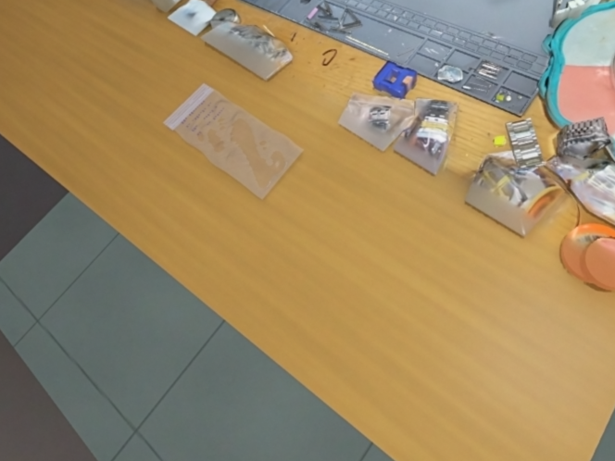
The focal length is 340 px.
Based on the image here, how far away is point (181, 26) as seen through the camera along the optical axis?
530mm

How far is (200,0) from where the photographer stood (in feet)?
1.754

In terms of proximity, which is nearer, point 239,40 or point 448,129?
point 448,129

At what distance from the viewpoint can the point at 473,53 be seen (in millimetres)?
330

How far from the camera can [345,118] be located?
36.5cm

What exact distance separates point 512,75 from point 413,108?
10.6cm

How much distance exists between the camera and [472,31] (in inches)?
13.40

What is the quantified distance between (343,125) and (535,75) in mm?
201

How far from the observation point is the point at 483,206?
267mm

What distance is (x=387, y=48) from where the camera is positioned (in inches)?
15.01

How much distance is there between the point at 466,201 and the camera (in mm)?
277

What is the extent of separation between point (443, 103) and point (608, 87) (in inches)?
5.99

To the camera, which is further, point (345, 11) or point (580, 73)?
point (345, 11)

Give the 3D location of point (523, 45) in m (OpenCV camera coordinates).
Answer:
(0.222, -0.194, 0.309)

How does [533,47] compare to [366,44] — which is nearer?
[533,47]

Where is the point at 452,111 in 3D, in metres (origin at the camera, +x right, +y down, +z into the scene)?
(0.143, -0.119, 0.313)

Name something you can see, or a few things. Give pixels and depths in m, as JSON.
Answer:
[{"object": "orange disc", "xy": [583, 253], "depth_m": 0.218}, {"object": "clear zip plastic bag", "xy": [217, 140], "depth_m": 0.412}]

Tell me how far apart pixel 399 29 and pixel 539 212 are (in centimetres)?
27.0
